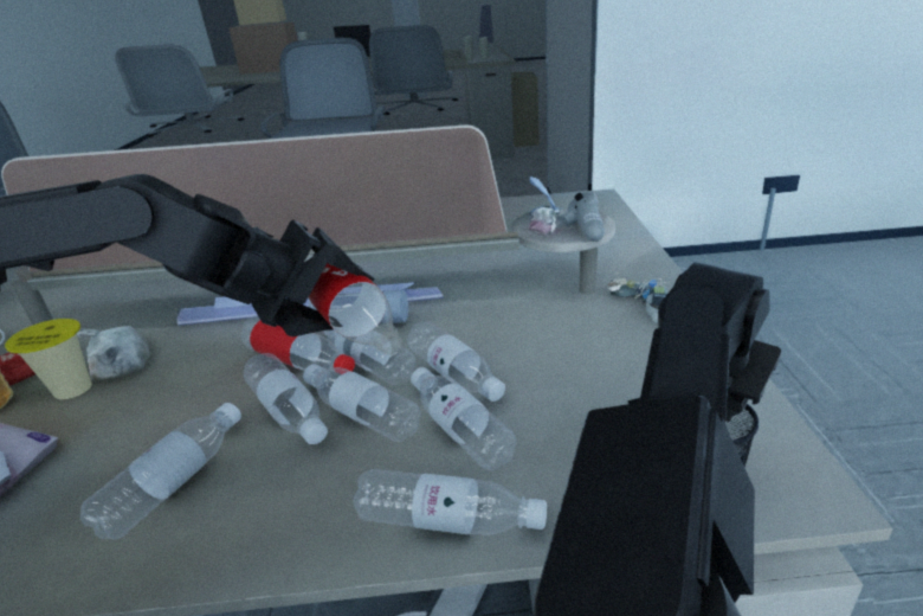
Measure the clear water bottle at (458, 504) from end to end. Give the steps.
Real size ≈ 18.8 cm
Edges: (355, 494), (526, 512)
Apparent size = √((526 − 355)² + (512 − 494)²) = 172 px
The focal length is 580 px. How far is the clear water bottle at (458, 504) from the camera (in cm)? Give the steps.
Distance from the camera = focal length × real size ÷ apparent size = 580 × 18.8 ÷ 172 = 63.4 cm
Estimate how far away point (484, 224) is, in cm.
103.2
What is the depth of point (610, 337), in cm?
97.9
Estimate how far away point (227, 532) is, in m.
0.666
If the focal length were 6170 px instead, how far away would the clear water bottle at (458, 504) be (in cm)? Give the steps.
Distance from the camera = focal length × real size ÷ apparent size = 6170 × 18.8 ÷ 172 = 674.4 cm
